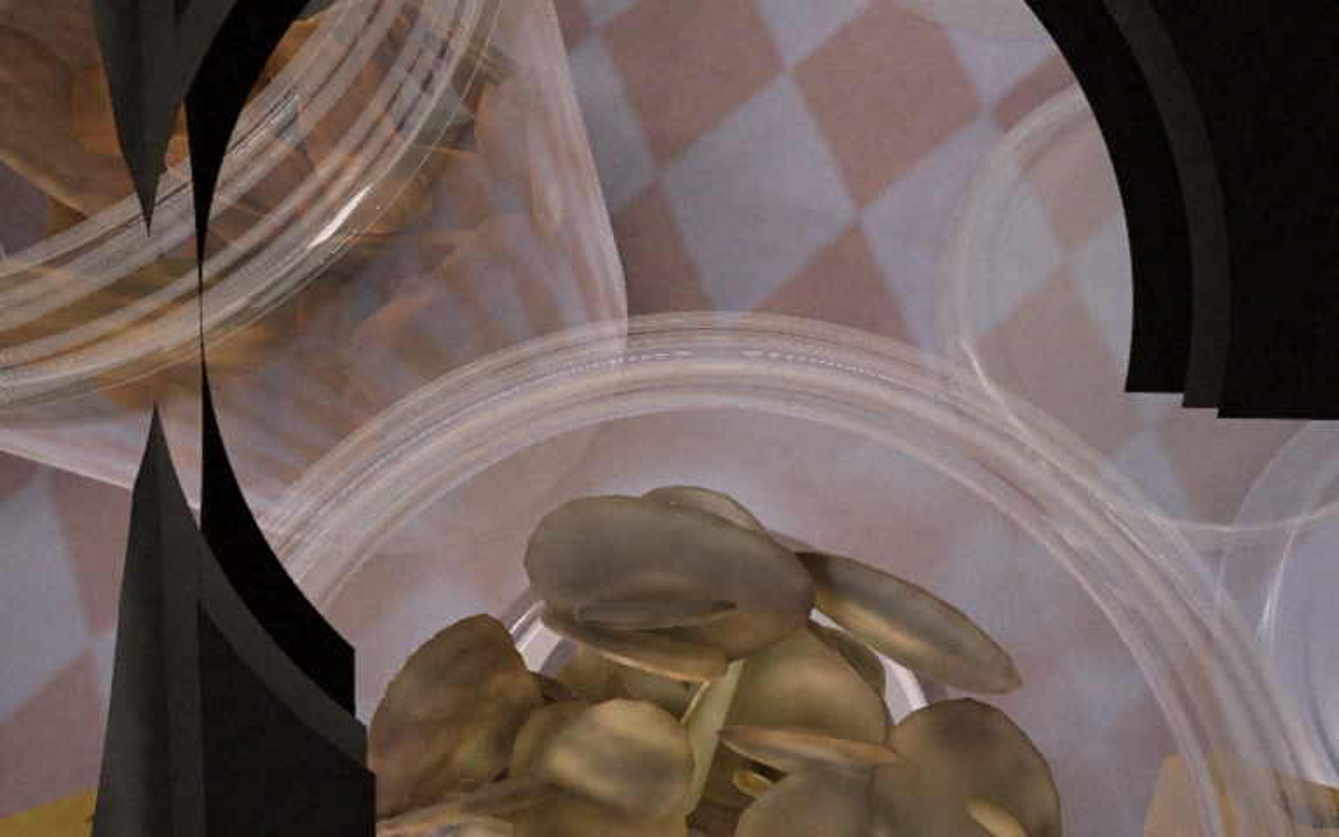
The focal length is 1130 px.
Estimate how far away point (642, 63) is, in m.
0.217
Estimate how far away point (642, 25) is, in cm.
21.8
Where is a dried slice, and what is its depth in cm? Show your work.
Pixel: (623, 761)
Edges: (552, 732), (692, 778)
Size in pixels = √((692 - 552)² + (778 - 732)²) = 147 px
Real size ≈ 1.7 cm
Depth = focal length · real size / size in pixels = 1130 · 1.7 / 147 = 13.1 cm
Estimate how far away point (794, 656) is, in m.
0.168
